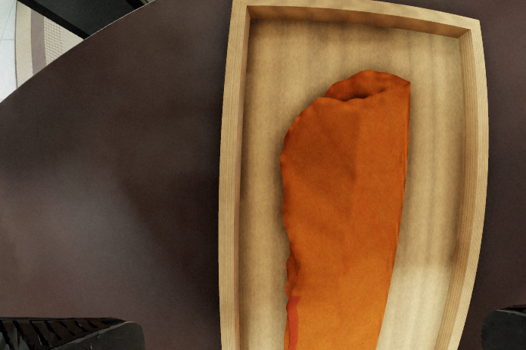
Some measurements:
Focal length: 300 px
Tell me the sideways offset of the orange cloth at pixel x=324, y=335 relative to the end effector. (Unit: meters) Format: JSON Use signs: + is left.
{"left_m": -0.013}
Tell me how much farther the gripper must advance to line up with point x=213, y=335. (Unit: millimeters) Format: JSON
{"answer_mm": 114}
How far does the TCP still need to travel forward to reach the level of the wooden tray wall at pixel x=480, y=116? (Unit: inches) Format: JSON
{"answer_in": 3.2}
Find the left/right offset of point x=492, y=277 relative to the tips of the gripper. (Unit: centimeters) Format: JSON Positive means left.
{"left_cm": -14.1}
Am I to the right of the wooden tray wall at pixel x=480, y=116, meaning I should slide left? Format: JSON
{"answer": false}
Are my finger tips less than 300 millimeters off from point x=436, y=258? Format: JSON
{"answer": true}
